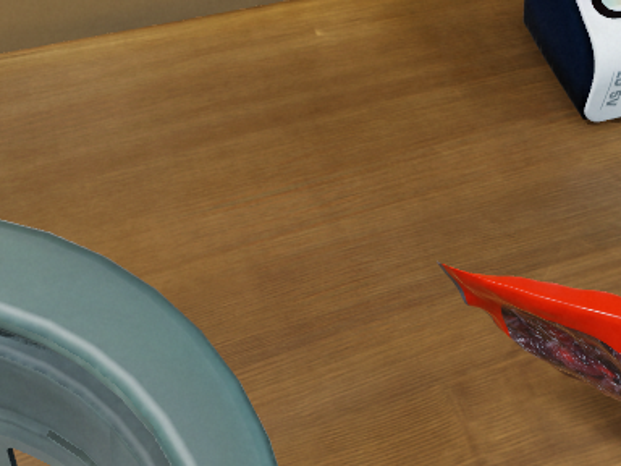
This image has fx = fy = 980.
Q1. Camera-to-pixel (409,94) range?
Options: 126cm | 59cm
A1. 59cm

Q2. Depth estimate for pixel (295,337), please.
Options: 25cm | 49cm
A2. 49cm

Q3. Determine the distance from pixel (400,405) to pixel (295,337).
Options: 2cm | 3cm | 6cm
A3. 6cm

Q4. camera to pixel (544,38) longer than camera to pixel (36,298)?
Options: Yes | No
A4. Yes

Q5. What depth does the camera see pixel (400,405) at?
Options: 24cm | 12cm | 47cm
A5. 47cm

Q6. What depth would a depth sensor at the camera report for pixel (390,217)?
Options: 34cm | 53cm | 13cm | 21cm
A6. 53cm

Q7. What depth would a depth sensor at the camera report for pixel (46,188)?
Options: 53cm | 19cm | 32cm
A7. 53cm

